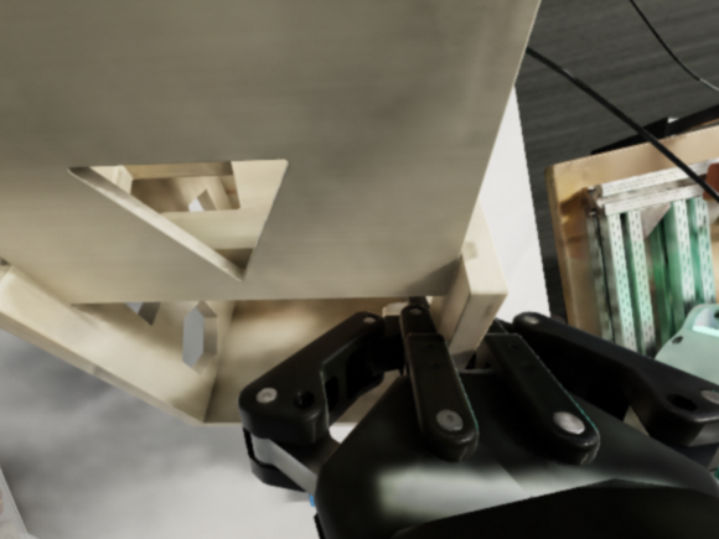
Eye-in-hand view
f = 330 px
Question: What's the range from the camera to the surface at [340, 519]? Use mm. Just the number.
Answer: 59

Question: From where the camera stands, is the surface at [61, 537] or the surface at [693, 93] closer?
Answer: surface at [61, 537]

Question: Not the pixel distance, the real one: how far is the surface at [61, 537] from the surface at [340, 519]? Use mm. Just the number.
Answer: 465

Question: What depth does the camera see the surface at [241, 368] at? Use mm. Just the number.
Answer: 204

Question: Find the depth of the surface at [620, 125]. Use mm. Just the number.
Answer: 1302

